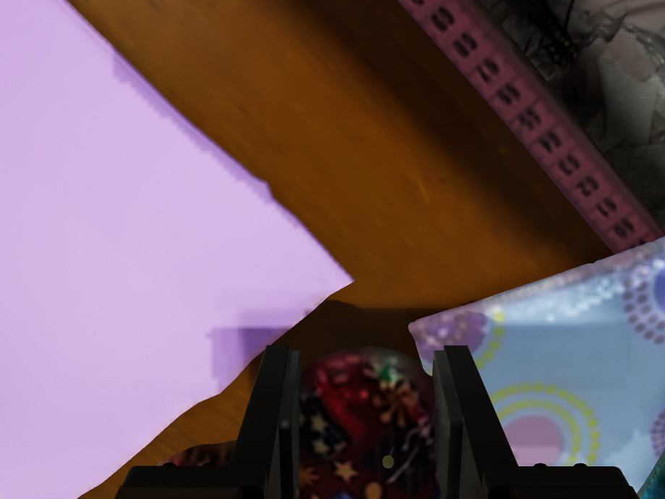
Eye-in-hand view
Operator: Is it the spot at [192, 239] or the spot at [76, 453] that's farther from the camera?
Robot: spot at [76, 453]
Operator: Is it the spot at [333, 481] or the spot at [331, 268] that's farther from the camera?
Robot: spot at [331, 268]
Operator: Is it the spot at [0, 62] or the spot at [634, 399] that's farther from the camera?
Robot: spot at [634, 399]
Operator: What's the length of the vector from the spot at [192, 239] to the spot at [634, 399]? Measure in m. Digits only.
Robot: 0.156
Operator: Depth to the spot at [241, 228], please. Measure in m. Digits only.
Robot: 0.234
